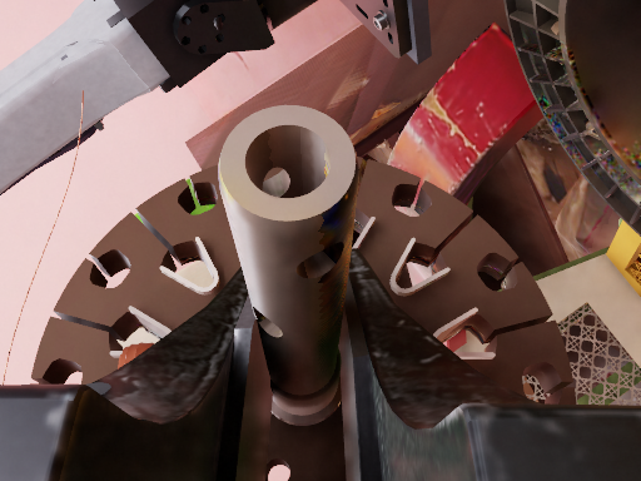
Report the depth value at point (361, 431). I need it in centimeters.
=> Depth: 8.7 cm.
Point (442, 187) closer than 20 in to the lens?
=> Yes.
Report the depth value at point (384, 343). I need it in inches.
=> Estimated at 3.7 in.
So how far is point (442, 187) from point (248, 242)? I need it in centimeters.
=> Approximately 29.0 cm.
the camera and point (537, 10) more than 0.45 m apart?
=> No.
